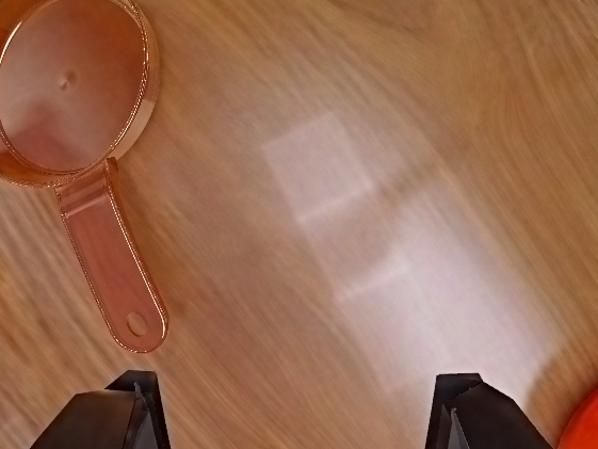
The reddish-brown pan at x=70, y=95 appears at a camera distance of 18.5 cm.
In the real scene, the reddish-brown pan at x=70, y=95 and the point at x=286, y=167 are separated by 9.0 cm, point to point.
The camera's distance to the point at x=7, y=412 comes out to 20.4 cm.
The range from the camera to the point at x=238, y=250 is 19.1 cm.
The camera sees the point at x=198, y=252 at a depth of 19.2 cm.
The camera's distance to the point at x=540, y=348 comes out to 19.0 cm.
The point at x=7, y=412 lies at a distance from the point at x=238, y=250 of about 13.8 cm.
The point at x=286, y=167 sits 18.7 cm from the camera.
